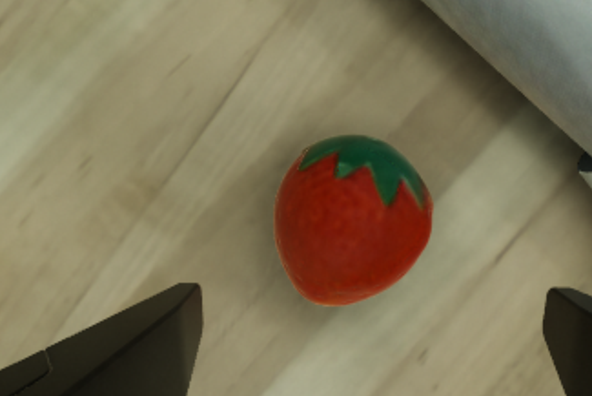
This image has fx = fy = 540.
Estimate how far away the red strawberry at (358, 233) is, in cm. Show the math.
Physical size: about 4.5 cm
Opposite edges: (313, 142), (386, 289)
Size in pixels = sqrt((386 - 313)^2 + (289 - 142)^2) = 164 px
Depth = focal length * physical size / size in pixels = 540 * 4.5 / 164 = 14.8 cm
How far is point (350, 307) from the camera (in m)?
0.17
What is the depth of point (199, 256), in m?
0.17
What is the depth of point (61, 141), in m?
0.17
